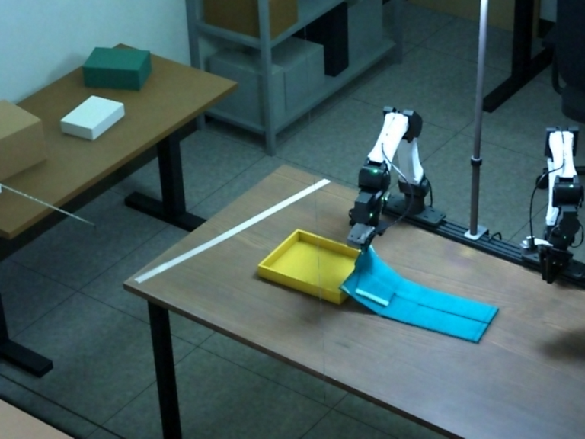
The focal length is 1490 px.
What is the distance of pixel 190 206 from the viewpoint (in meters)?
6.156

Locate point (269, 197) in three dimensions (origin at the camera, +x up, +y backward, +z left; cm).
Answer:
(7.3, -484.3, 7.6)

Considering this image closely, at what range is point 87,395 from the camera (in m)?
5.190

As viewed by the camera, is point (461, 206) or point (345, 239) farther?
point (461, 206)

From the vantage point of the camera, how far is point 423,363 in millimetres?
4115

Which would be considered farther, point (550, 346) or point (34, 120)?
point (34, 120)

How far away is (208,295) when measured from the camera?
4.415m

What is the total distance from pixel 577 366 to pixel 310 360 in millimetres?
737

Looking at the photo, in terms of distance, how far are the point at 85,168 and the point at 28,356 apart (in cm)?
73.1

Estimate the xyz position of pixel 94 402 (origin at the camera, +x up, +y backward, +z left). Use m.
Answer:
(-0.636, -5.159, 0.689)

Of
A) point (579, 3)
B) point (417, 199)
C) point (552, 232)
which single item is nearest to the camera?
point (552, 232)

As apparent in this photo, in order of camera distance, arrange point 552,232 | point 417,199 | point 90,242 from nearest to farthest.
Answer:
1. point 552,232
2. point 417,199
3. point 90,242

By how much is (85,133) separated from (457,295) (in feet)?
5.310

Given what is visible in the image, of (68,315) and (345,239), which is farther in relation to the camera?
(68,315)

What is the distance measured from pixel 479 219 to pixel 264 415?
4.686 feet

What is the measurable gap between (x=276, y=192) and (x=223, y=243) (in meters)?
0.325

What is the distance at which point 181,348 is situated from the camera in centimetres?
538.7

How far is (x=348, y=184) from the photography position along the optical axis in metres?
6.254

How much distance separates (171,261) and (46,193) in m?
0.681

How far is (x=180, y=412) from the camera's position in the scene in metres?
5.099

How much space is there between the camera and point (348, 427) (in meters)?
5.005

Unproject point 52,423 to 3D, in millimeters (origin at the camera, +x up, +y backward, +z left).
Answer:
(-697, -5079, 819)

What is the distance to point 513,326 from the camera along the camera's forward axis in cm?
423.6
